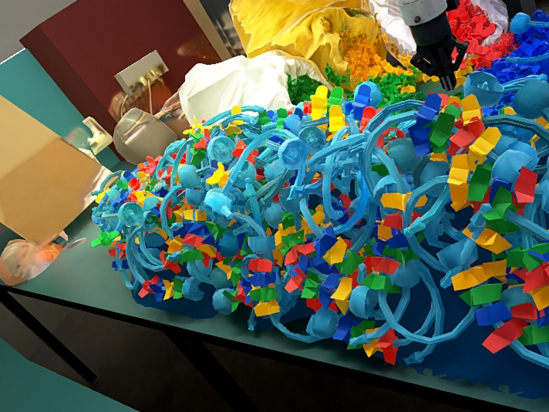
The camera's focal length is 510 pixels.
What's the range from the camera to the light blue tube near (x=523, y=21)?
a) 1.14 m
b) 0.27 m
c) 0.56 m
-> a)
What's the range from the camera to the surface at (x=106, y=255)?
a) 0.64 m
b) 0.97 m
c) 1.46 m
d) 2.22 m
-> c)
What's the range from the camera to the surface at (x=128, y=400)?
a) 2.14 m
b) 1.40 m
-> a)
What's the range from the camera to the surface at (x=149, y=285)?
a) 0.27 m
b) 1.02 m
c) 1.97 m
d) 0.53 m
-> b)
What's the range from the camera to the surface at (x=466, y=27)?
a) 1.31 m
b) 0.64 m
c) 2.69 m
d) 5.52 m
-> a)
